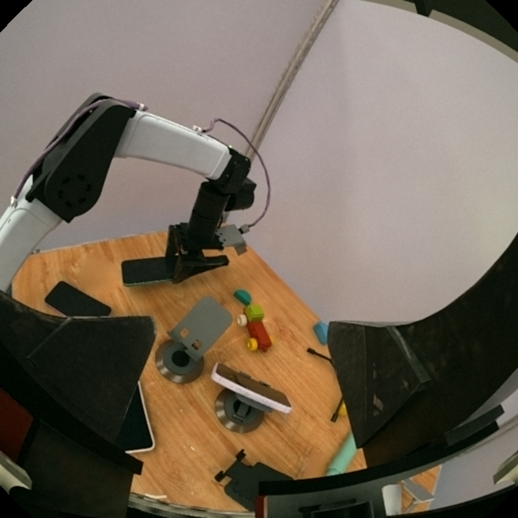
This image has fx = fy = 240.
Q1. Which vertical adjustment, up or down in the camera picture, aims the jaws straight at the round phone stand at pixel 189,361? Reply in plain English.
A1. It has to go down to point at the round phone stand at pixel 189,361.

Q2. Lateral offset, tool tip to the phone at pixel 253,391? Reply in plain English.
A2. Roughly 0.003 metres to the right.

Q3. Pixel 193,418 on the left side of the tool?
A3. Yes

Q4. Is the black phone at pixel 162,268 less than 0.25 metres away from the gripper tips or not?
A4. No

